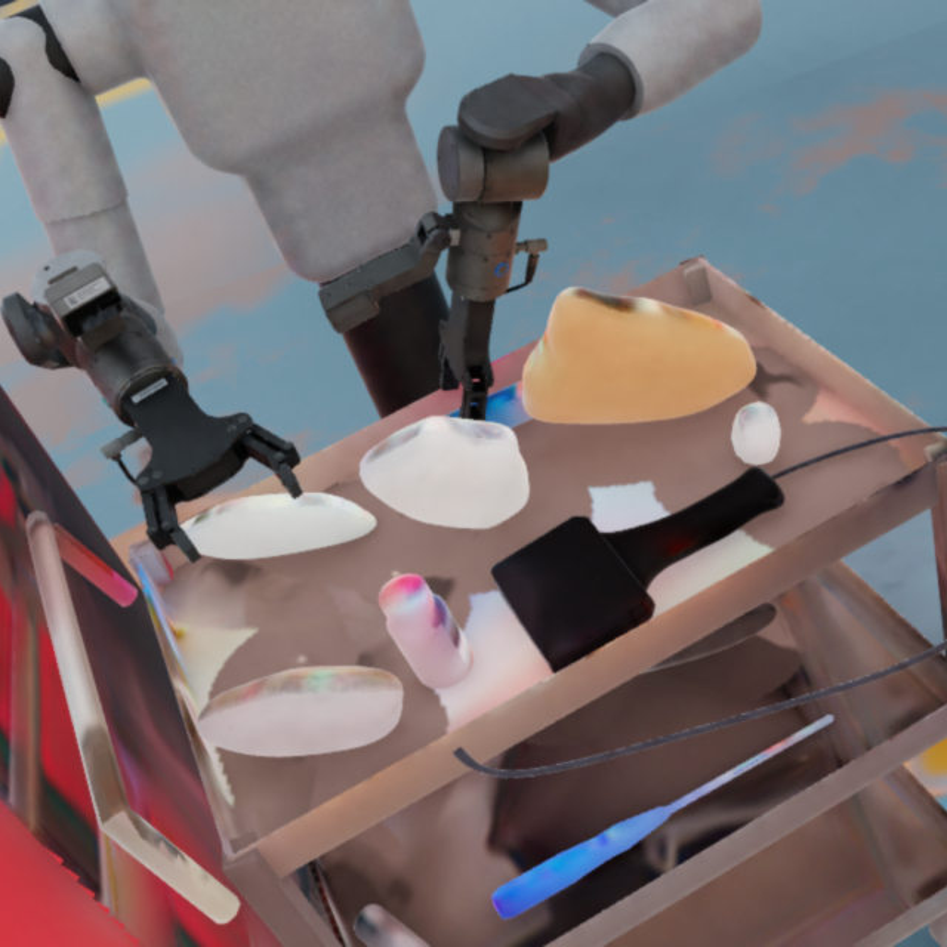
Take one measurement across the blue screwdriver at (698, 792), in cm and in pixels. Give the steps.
Physical span ≈ 37.7 cm
Edges: (495, 908), (833, 715)
Apparent span = sqrt((833 - 495)^2 + (908 - 715)^2) = 389 px
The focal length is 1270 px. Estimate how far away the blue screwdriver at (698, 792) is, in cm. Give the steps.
Distance = focal length * physical span / apparent span = 1270 * 37.7 / 389 = 123.1 cm
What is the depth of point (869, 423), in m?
1.108
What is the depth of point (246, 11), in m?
1.156
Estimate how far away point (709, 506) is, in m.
1.033
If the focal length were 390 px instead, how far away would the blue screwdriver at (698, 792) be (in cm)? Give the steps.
Distance = focal length * physical span / apparent span = 390 * 37.7 / 389 = 37.8 cm
